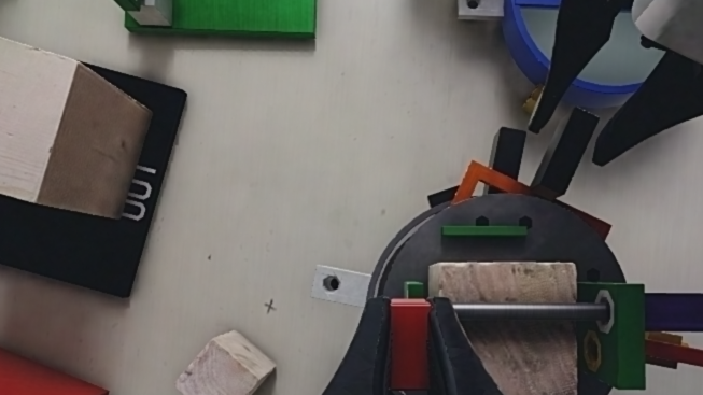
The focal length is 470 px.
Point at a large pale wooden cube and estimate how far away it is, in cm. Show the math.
Pixel: (41, 108)
Edge pixels: (29, 201), (71, 59)
Span in pixels = √((71 − 29)² + (201 − 59)²) = 148 px
True span ≈ 7.8 cm
Depth = focal length × true span ÷ span in pixels = 470 × 7.8 ÷ 148 = 24.8 cm
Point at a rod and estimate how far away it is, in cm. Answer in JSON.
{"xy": [596, 309], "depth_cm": 15.7}
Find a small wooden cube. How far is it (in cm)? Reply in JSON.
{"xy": [226, 354], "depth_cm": 29.0}
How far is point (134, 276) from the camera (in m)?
0.328
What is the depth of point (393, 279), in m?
0.215
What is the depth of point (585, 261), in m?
0.215
